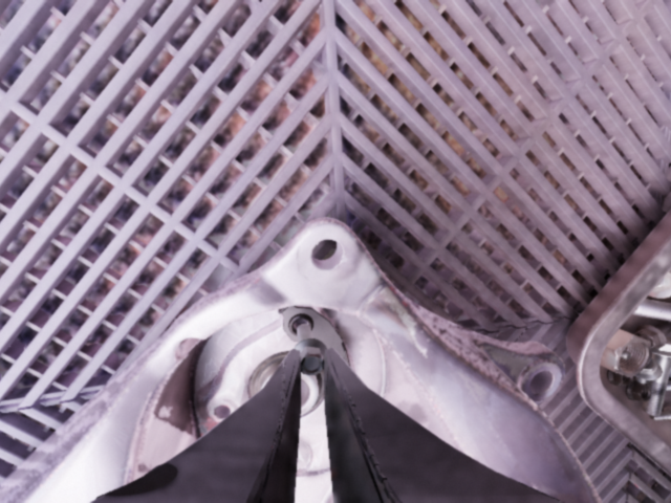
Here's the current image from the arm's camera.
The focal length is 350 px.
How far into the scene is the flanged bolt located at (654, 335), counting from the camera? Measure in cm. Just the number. 22.1
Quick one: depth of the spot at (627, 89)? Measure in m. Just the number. 0.200
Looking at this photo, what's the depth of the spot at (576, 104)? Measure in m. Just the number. 0.195
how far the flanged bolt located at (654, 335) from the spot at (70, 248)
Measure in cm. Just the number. 31.8
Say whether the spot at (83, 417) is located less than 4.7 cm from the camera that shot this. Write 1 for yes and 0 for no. 0
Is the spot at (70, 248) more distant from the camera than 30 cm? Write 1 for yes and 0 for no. 0
